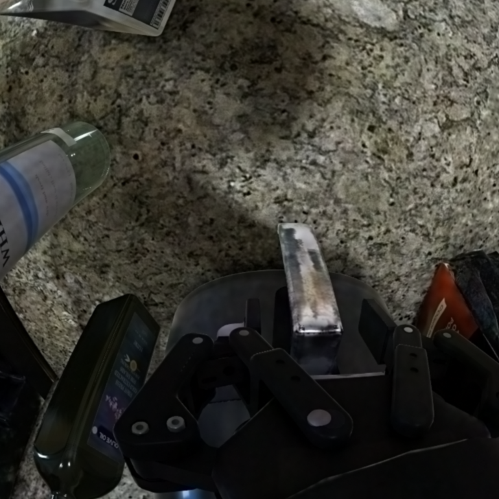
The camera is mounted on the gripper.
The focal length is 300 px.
Up/down (gripper camera) from the tool axis to pixel (487, 180) ... Up
up-down alignment to the dark green bottle seen at (100, 375), tool frame ... 10 centimetres down
lateral correction for the dark green bottle seen at (100, 375) ... Left
pixel (18, 72)/pixel (245, 240) closer to jaws ... Pixel (245, 240)
side shift to align with pixel (487, 180) ... 23 centimetres to the right
axial distance tip to the dark green bottle seen at (100, 375) ... 5 centimetres
